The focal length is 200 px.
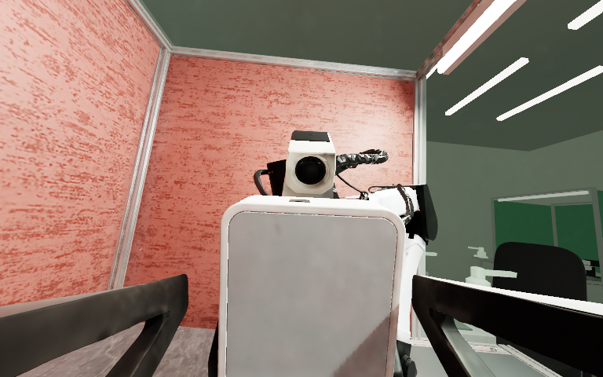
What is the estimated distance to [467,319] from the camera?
2.20 inches

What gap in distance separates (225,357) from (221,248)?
4.4 centimetres

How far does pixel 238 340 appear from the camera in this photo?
3.07 inches

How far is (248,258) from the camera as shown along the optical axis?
0.075m

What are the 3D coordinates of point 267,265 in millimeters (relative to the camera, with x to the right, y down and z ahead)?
(-13, 29, 76)

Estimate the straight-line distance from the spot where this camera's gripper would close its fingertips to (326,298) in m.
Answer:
0.011

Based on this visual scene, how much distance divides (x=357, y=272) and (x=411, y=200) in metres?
0.288

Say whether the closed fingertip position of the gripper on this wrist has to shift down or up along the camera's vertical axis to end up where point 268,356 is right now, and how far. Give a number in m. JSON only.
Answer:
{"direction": "down", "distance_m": 0.021}

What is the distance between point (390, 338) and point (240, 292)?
60 mm

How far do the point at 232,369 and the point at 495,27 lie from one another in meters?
0.784

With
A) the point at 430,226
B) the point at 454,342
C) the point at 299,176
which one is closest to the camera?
the point at 454,342

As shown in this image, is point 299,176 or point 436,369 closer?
point 299,176

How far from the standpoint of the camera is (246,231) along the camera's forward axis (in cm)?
7.5

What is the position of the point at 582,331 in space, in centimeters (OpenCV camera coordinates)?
(4.7, 2.4, 3.4)

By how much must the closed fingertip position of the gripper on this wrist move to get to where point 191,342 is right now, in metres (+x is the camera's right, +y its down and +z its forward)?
(-0.291, 0.366, 0.455)

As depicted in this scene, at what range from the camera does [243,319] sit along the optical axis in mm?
77

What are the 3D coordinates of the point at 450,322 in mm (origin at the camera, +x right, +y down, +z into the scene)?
(51, 46, 69)

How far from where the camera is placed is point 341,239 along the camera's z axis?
7.5 cm

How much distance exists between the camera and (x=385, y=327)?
0.253 ft

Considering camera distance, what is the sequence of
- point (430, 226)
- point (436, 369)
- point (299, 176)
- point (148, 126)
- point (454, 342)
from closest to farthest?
1. point (454, 342)
2. point (299, 176)
3. point (430, 226)
4. point (436, 369)
5. point (148, 126)

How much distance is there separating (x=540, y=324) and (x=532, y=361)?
99.6 cm

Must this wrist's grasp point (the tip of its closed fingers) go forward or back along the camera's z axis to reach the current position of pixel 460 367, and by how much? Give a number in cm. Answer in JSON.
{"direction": "back", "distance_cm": 2.5}

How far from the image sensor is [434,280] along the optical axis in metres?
0.069

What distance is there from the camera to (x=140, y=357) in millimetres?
61

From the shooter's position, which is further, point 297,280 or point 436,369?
point 436,369

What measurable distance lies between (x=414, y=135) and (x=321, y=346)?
2.818ft

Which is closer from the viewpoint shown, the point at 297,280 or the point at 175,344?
the point at 297,280
